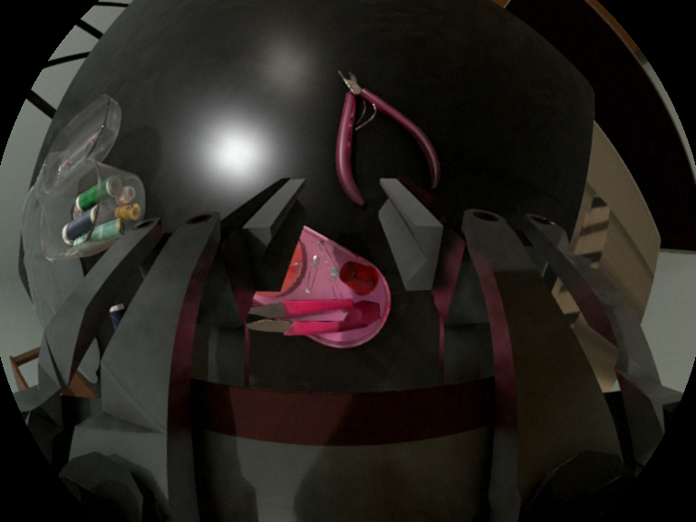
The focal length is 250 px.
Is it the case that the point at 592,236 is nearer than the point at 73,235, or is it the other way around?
the point at 73,235

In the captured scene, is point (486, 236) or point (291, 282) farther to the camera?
point (291, 282)

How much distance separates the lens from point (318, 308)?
6.36 inches

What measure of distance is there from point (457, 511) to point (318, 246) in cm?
16.1

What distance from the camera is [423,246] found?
61 mm

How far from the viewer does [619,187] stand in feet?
1.009

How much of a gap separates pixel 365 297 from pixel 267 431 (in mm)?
155

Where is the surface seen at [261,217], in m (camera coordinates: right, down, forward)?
(-0.023, -0.012, 0.064)

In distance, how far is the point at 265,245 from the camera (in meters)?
0.060

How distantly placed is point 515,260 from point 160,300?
4.7 centimetres

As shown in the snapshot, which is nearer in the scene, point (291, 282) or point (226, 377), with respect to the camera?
point (226, 377)

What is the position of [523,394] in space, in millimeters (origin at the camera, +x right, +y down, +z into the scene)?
(13, 10, 13)

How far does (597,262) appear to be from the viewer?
0.318m

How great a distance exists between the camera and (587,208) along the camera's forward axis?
30.9 cm

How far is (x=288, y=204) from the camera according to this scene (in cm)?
7.7

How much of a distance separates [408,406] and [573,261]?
0.134 feet

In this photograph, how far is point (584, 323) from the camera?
1.072 feet
